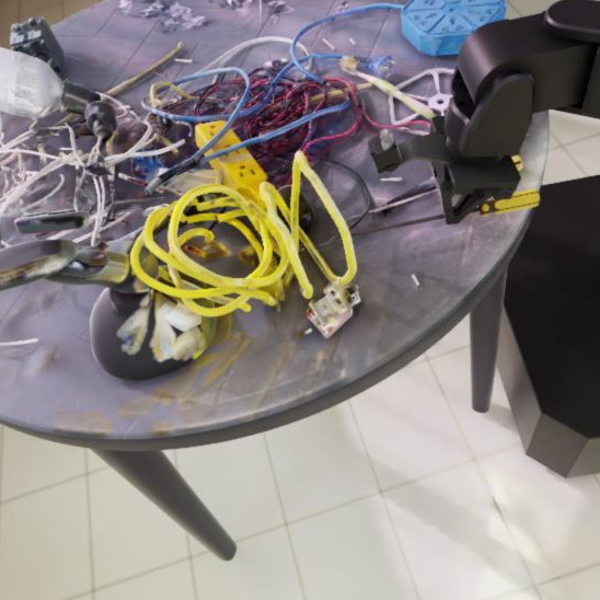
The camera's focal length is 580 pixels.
Q1. Between the yellow extension cord coil seen at x=193, y=202 and the spot at pixel x=10, y=194, what's closest to the camera?
A1. The yellow extension cord coil seen at x=193, y=202.

Q2. which is nearer, the black lamp holder seen at x=103, y=122 or the spot at pixel x=296, y=194
A2. The spot at pixel x=296, y=194.

Q3. At what distance from the camera does the spot at pixel x=148, y=370 appear?
A3. 60.5 centimetres.

Q4. Estimate the camera's range to the spot at pixel x=488, y=400.
A4. 121.8 centimetres.

Q5. How much distance separates the camera from the spot at pixel x=189, y=107?
A5. 89.2 centimetres.

Q6. What distance is the spot at pixel x=519, y=266 from the camera at?
A6. 119.7 centimetres.

Q7. Need depth of the spot at pixel x=500, y=344 from the camera.
A7. 122.8 centimetres.

